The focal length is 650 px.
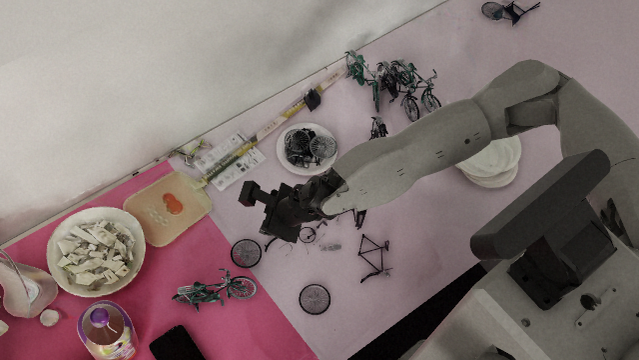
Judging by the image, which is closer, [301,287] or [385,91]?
[301,287]

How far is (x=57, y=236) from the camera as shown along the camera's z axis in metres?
1.413

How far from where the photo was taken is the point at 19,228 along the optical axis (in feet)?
4.696

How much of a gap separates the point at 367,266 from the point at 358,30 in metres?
0.615

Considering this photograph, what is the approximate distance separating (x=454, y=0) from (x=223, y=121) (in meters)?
0.760

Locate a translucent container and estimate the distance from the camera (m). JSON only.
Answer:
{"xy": [15, 276], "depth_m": 1.292}

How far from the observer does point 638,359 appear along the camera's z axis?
2.040 feet

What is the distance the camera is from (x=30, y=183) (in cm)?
133.2

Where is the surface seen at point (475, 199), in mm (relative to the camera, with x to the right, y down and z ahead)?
(375, 47, 1565)

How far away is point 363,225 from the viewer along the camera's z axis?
151.3cm

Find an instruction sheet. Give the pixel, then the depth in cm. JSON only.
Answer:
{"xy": [242, 169], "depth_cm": 155.6}

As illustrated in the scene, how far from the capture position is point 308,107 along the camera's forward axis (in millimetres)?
1647

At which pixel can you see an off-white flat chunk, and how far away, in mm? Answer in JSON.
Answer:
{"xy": [90, 277], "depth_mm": 1375}

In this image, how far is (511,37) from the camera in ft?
5.920

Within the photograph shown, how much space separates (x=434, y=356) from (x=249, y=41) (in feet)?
2.629

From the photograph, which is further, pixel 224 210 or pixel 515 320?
pixel 224 210

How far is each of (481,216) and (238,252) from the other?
0.578 metres

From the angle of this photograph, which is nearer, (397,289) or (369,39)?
(397,289)

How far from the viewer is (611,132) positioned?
39.51 inches

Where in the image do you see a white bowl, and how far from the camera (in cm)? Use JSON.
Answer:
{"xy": [76, 219], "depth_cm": 143.4}

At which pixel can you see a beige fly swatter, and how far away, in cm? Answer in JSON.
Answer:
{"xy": [169, 203], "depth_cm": 150.2}

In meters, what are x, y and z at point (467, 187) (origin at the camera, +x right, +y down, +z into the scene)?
(0.359, 0.018, 1.578)
